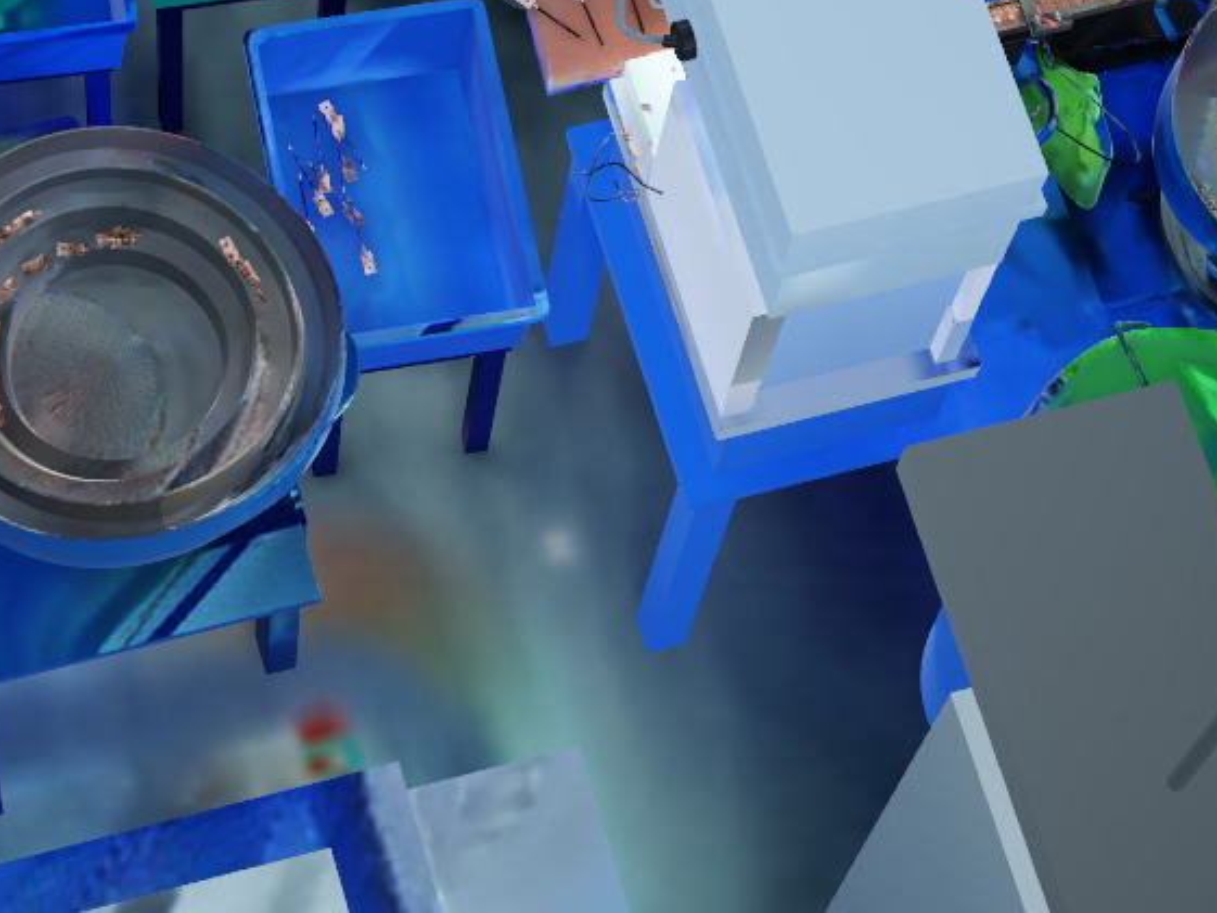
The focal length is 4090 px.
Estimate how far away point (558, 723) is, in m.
5.23
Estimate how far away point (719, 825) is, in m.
5.19
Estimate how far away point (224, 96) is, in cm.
555.7
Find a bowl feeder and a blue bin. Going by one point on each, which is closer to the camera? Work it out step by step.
Bowl feeder: at (187, 369), depth ≈ 450.4 cm
Blue bin: at (434, 53), depth ≈ 511.2 cm
Depths: 450.4 < 511.2
Closer to the camera: bowl feeder
